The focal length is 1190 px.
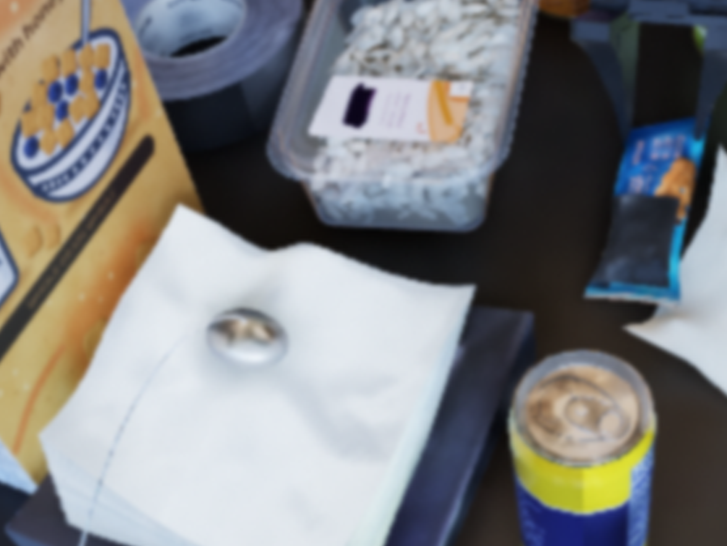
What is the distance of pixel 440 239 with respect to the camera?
28.34 inches

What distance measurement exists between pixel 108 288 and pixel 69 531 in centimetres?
13.8

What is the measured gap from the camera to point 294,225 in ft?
2.45

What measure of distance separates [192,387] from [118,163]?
0.449 feet

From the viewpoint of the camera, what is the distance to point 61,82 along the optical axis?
22.79 inches

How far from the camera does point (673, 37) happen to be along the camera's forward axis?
2.618 feet

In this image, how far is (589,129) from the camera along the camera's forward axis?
0.76 m

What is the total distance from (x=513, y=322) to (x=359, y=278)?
0.09m

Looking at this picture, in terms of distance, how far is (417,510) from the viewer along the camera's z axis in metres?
0.57

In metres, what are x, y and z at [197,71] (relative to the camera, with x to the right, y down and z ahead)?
(-0.107, -0.128, 0.782)

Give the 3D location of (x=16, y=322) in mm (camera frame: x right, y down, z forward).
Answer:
(-172, 25, 588)

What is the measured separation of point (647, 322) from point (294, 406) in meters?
0.21

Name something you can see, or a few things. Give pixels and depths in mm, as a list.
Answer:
- snack wrapper (655, 228): 683 mm
- black napkin holder (45, 536): 584 mm

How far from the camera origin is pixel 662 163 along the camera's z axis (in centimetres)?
71.2

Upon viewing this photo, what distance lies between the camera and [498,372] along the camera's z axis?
1.996 feet
